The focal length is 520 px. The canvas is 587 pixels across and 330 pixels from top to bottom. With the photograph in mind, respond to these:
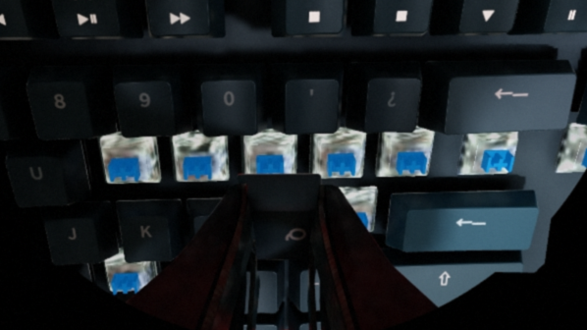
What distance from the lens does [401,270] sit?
154mm

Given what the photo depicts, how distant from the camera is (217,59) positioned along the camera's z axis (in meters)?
0.14

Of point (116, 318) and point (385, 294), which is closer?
point (116, 318)

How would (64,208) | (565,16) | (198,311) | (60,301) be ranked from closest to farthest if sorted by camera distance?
(60,301) < (198,311) < (565,16) < (64,208)

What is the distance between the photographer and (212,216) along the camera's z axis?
9.5 cm

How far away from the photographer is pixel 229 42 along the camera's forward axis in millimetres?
133

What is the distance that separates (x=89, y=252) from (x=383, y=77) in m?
0.09

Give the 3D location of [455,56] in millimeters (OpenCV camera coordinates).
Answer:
(43, -29, 139)

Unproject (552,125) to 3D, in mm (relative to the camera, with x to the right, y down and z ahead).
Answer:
(64, -10, 132)

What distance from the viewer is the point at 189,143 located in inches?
5.52

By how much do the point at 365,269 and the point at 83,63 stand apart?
9.4cm

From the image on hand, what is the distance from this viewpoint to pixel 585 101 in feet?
0.46

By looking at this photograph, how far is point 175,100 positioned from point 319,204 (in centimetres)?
4.5

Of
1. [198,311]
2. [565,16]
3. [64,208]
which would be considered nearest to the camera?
[198,311]

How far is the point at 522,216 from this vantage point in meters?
0.15

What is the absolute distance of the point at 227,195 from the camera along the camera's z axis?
104 millimetres

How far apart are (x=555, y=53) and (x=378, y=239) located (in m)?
0.07

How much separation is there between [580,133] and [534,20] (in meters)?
0.04

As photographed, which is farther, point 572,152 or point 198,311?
point 572,152

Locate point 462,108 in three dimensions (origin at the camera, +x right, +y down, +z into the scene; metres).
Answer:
(0.041, -0.014, 0.127)

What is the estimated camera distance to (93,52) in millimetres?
132

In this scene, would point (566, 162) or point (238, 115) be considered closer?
point (238, 115)

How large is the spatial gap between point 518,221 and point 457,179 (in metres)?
0.02
